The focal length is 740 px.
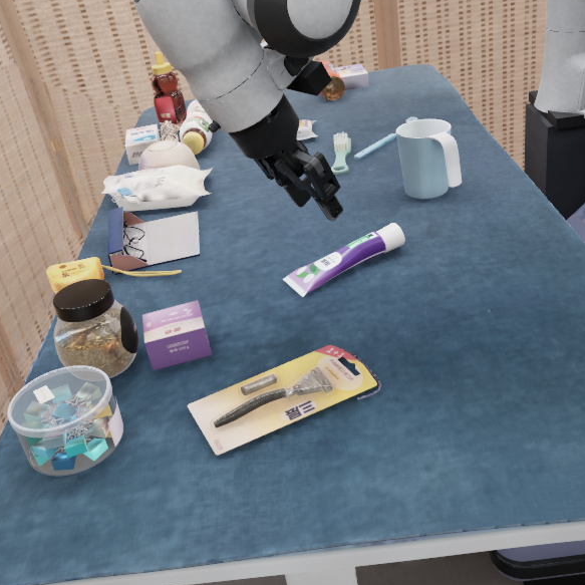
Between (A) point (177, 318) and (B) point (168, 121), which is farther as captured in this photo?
(B) point (168, 121)

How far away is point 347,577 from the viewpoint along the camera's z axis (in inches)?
33.23

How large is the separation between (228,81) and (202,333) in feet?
0.907

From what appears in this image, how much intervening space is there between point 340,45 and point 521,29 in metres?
0.519

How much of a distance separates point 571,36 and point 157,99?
0.830 m

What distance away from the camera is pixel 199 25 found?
695 mm

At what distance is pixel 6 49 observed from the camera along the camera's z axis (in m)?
1.897

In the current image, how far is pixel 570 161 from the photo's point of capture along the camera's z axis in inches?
53.01

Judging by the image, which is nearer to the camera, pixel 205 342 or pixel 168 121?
pixel 205 342

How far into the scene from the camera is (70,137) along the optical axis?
2.092 metres

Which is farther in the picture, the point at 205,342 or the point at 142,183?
the point at 142,183

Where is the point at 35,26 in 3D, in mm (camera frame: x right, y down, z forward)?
(-676, -699, 1923)

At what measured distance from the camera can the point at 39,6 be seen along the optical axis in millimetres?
1900

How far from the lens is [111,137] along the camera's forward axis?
211.0cm

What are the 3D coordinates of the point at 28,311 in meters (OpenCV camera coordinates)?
(-0.704, 0.051, 1.961)

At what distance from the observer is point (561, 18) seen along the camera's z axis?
1252mm

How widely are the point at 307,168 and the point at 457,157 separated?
34.0 cm
